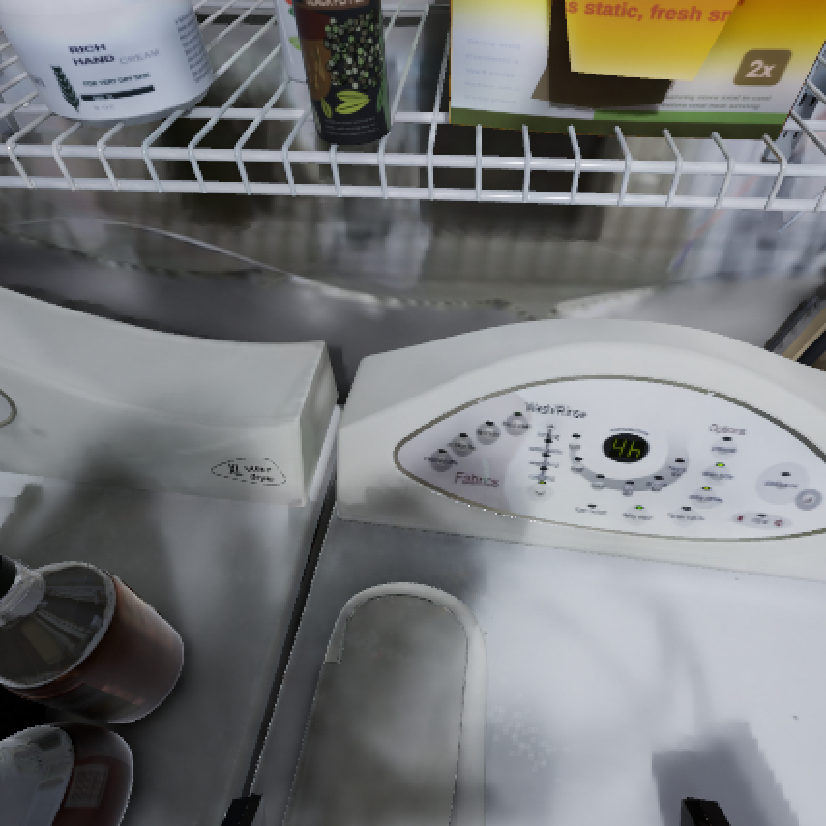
**Where is the clear bottle @ (x=59, y=616) left-right relative to the gripper fingers, and how far, in mm? Number only. Count right as positive.**
-208

**sideways offset the small black container @ (x=327, y=6) vs gripper
In mm, please. Number only. Count right as positive.**
-54

**Give the lateral move that would center the gripper on the white jar @ (x=103, y=29). In mm, please. Number only. Count right as positive.**
-173

**How much lateral travel brings the tool tip in line with the spot at pixel (x=567, y=736), in mm? Number only. Use signs: + is right.**
+83

**Tell me how far the end effector's fingertips are from the spot at pixel (x=416, y=618). In mm, please. Number only.**
297

**Left or right of the claw is the spot at pixel (x=505, y=697)?**
right

